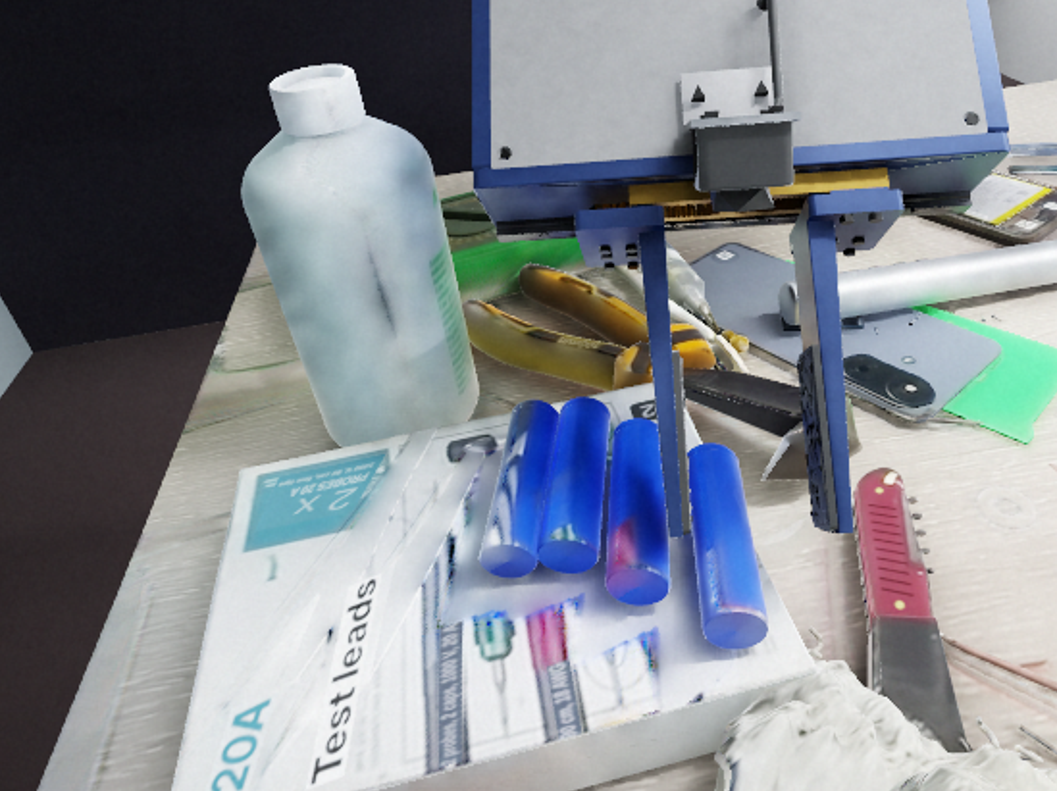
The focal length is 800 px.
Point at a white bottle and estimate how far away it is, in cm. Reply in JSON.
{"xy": [360, 289], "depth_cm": 28.9}
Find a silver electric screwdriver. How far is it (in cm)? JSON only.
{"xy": [980, 266], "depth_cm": 38.1}
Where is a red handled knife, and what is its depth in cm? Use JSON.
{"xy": [902, 572], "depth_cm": 25.1}
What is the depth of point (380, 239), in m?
0.283
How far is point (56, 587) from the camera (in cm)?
126.6
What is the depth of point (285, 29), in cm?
159.8
